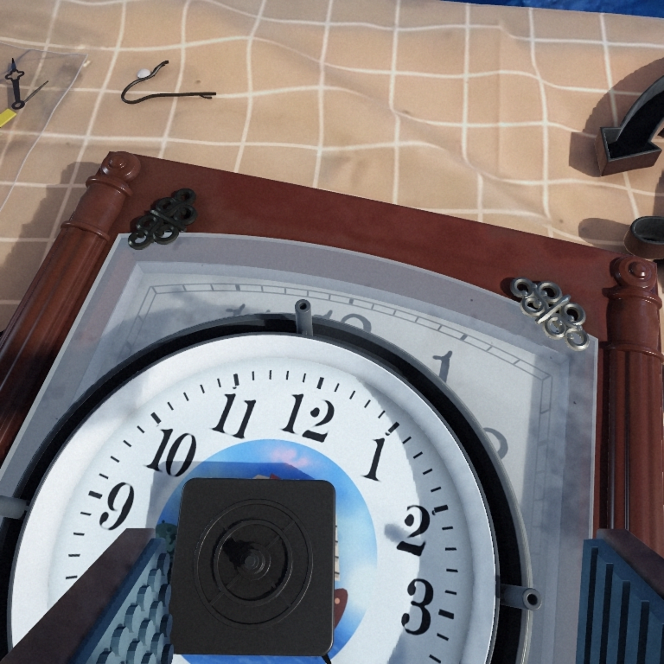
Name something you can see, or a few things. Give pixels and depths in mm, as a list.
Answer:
- dark openwork ornament [153,231]: 253 mm
- small black square box [252,600]: 171 mm

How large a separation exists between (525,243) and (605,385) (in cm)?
8.0

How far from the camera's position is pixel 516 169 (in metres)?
0.322

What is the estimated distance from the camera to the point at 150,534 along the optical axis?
81 mm

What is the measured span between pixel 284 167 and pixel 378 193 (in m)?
0.063

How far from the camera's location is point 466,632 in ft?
0.597

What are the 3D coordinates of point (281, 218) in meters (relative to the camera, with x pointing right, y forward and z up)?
(-0.026, 0.265, 0.059)

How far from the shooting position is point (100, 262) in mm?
252

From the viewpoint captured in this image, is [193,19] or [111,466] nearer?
[111,466]

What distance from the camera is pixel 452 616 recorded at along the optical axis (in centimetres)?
18.4

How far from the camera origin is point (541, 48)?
365 millimetres

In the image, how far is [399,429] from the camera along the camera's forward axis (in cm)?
21.2

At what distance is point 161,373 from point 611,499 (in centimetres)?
18.9

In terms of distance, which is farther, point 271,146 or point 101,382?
point 271,146

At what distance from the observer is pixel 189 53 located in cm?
35.8

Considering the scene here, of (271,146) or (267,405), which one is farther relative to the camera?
(271,146)

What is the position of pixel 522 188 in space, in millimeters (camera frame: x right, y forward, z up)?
(118, 316, 89)

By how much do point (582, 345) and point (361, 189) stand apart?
0.158m
